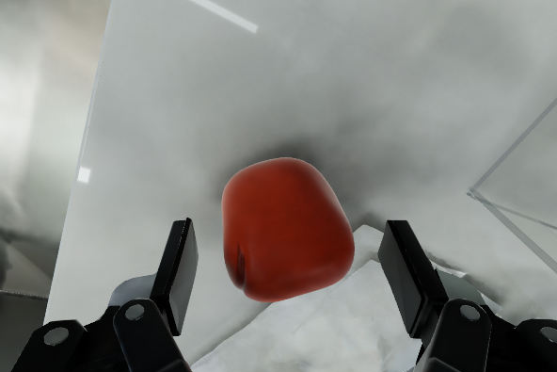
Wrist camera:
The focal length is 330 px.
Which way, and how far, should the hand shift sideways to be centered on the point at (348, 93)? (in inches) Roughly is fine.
1 inch right, more or less.
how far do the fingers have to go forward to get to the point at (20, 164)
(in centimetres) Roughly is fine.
16 centimetres.
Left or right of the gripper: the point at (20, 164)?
Should be left.
